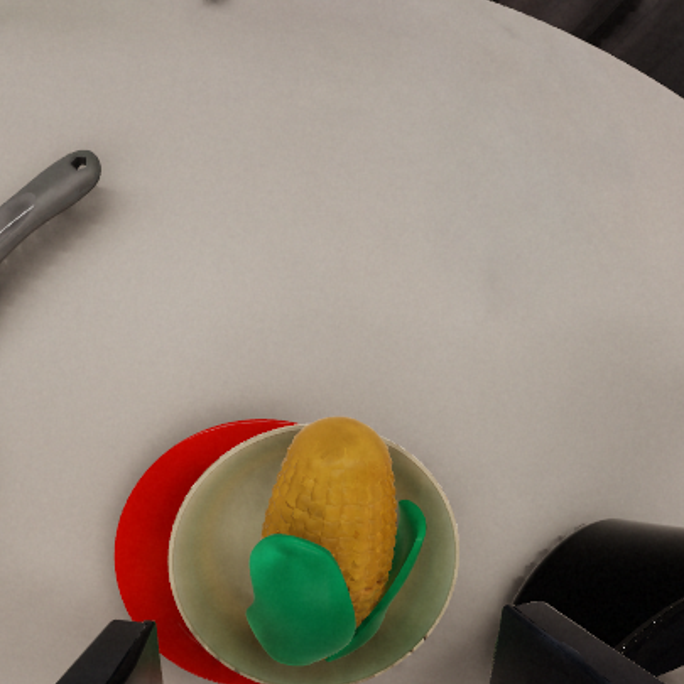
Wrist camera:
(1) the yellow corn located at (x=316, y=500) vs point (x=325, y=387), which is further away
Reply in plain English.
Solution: It would be point (x=325, y=387).
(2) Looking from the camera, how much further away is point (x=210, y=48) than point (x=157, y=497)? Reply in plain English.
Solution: My estimate is 4.3 centimeters.
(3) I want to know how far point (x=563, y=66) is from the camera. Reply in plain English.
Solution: 23.8 centimeters or so.
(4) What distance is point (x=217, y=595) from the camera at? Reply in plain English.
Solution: The camera is 12.5 centimeters from point (x=217, y=595).
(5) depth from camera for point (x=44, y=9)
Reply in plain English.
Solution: I'd estimate 15.7 centimeters.
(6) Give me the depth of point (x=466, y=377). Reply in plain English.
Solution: About 17.7 centimeters.
